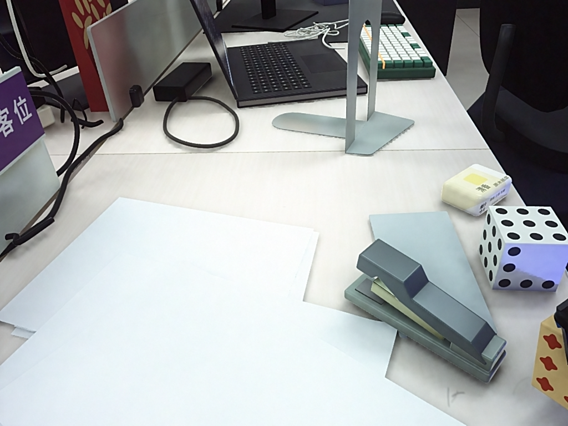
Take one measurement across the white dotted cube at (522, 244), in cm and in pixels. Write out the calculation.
Real span ≈ 7.9 cm
Edge pixels: (521, 290), (524, 206)
Apparent span = √((524 - 521)² + (290 - 206)²) = 84 px
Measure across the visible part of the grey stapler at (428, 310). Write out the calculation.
Real span ≈ 4.7 cm
Edge pixels: (411, 338), (442, 290)
Apparent span = √((442 - 411)² + (338 - 290)²) = 57 px
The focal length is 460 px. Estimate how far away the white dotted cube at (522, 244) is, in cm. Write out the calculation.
Distance = focal length · real span / apparent span = 460 · 7.9 / 84 = 43.3 cm
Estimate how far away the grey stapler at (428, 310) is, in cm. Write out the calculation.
Distance = focal length · real span / apparent span = 460 · 4.7 / 57 = 37.9 cm
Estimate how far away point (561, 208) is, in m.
1.08
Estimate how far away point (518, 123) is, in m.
1.33
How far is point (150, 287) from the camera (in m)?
0.45
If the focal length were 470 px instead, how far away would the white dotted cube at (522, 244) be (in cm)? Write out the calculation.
Distance = focal length · real span / apparent span = 470 · 7.9 / 84 = 44.2 cm
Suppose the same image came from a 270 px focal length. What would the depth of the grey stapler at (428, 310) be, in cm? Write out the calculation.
Distance = focal length · real span / apparent span = 270 · 4.7 / 57 = 22.3 cm
